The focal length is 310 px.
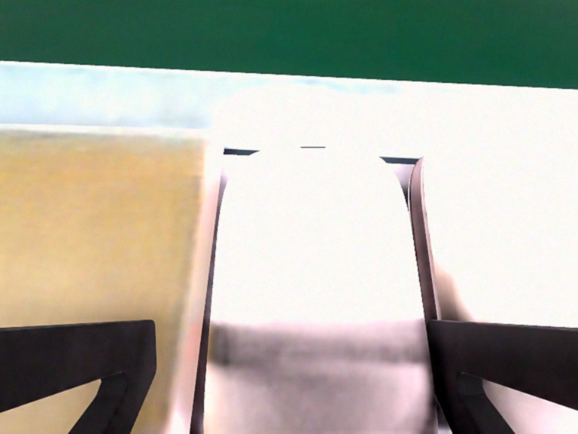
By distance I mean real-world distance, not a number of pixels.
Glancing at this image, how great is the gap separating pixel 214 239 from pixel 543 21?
0.21 metres

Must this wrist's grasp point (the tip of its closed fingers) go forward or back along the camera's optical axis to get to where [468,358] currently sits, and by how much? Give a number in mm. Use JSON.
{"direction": "back", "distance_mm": 19}

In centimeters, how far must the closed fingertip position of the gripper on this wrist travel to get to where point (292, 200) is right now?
3.8

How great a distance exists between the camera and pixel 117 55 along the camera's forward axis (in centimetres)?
15.8

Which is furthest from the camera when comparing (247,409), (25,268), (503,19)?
(503,19)

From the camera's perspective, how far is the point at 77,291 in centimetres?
10.9

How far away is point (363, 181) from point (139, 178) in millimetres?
89

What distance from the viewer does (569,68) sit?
0.519 ft

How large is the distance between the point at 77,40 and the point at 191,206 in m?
0.12

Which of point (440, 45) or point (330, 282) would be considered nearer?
point (330, 282)

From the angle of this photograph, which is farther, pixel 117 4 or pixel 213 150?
pixel 117 4

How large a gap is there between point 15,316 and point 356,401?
4.50 inches

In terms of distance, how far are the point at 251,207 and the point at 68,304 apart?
77mm

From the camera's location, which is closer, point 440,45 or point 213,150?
point 213,150

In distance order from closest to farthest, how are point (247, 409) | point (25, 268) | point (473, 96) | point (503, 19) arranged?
point (247, 409), point (25, 268), point (473, 96), point (503, 19)

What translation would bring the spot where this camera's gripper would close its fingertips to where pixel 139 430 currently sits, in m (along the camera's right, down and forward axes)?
(-0.046, 0.031, 0.013)

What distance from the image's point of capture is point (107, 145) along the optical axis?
129 millimetres

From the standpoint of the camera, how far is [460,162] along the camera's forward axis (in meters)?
0.09

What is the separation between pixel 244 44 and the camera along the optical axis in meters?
0.16

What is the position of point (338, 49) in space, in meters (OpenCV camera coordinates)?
(0.025, -0.086, 0.161)

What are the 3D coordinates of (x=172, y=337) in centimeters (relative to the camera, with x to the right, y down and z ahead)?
(-3.9, 4.0, 10.4)

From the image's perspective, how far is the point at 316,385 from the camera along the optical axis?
0.219 ft

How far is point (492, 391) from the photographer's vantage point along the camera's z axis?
71 millimetres

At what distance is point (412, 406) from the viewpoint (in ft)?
0.22

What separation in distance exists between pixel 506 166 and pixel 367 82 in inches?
3.18

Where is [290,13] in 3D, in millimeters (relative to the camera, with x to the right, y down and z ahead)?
(1, -110, 169)

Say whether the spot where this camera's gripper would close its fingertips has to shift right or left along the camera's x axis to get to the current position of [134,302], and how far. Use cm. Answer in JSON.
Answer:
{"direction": "left", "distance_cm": 5.4}
